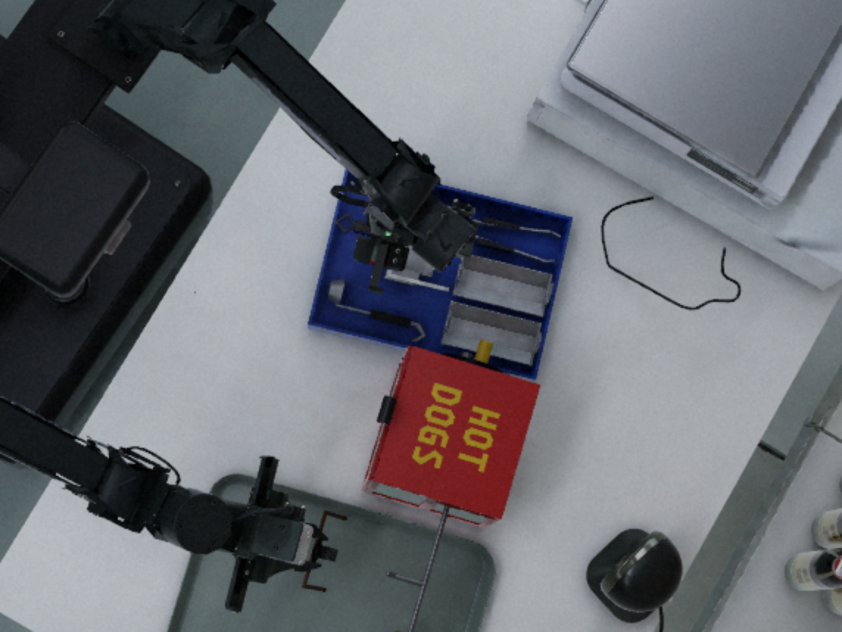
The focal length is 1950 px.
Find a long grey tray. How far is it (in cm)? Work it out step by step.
Position in the image: (490, 276)
Edge pixels: (456, 273), (550, 297)
Span in pixels = sqrt((550 - 456)**2 + (297 - 273)**2) = 97 px
Real span ~ 11.5 cm
Distance from the camera = focal length * real span / span in pixels = 1950 * 11.5 / 97 = 231.2 cm
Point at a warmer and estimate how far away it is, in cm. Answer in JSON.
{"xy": [470, 469], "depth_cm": 215.4}
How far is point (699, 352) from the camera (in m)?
2.39
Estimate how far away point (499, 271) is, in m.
2.35
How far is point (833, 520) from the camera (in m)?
2.53
